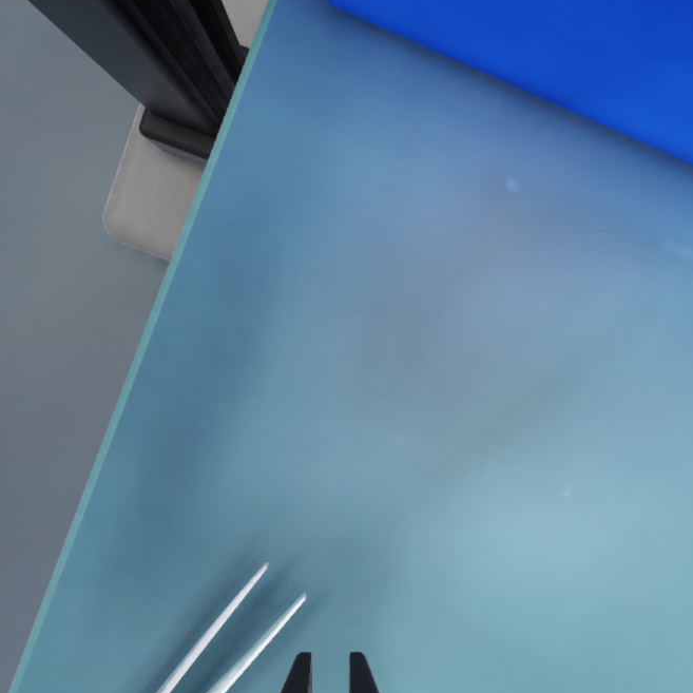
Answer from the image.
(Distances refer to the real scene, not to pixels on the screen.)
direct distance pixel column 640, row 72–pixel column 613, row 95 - 1.2 cm
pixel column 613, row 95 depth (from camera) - 10.7 cm
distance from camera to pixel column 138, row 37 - 31.4 cm
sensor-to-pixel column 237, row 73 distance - 50.1 cm
